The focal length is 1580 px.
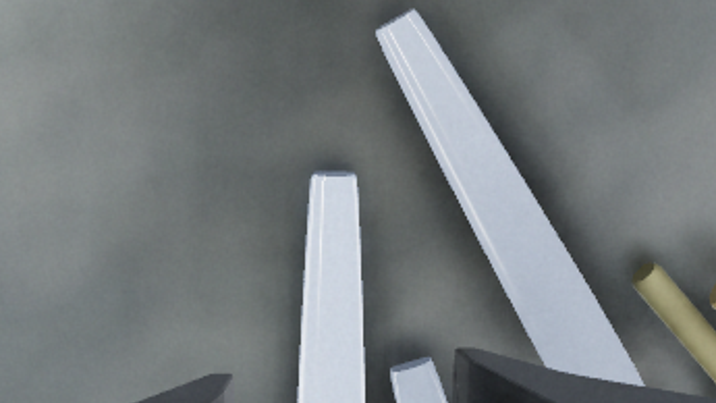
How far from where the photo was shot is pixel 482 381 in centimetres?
14.9

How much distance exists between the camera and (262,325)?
0.227 m

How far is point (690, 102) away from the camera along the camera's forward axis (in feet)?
0.713

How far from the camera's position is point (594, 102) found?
21.7cm

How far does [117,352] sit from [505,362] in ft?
0.293

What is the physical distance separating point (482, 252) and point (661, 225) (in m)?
0.025

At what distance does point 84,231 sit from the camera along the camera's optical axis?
0.726ft

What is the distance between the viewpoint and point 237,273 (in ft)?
0.735

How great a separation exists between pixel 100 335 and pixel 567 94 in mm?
74

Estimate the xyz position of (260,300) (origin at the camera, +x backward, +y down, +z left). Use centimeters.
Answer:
(-22.6, 1.4, 1.4)

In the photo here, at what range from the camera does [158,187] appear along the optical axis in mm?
219

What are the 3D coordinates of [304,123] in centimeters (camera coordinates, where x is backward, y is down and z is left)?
(-21.7, -1.1, 0.7)

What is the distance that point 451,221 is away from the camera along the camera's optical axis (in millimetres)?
222

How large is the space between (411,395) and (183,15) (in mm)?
63

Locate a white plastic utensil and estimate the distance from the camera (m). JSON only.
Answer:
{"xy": [461, 148], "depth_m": 0.212}
